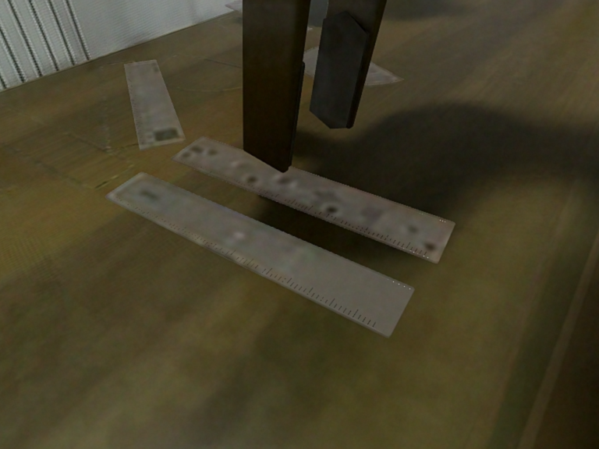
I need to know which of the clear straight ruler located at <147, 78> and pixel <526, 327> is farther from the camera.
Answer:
The clear straight ruler located at <147, 78>
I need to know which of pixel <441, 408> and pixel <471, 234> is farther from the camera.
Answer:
Pixel <471, 234>
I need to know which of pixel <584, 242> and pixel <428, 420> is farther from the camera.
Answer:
Pixel <584, 242>
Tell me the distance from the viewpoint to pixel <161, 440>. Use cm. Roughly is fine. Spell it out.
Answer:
Thirteen centimetres
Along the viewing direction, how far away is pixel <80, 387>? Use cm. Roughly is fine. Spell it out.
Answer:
Fourteen centimetres
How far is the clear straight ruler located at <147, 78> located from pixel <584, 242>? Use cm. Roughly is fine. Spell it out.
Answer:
Thirty-two centimetres
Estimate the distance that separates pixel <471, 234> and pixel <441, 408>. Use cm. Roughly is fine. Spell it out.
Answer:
Nine centimetres
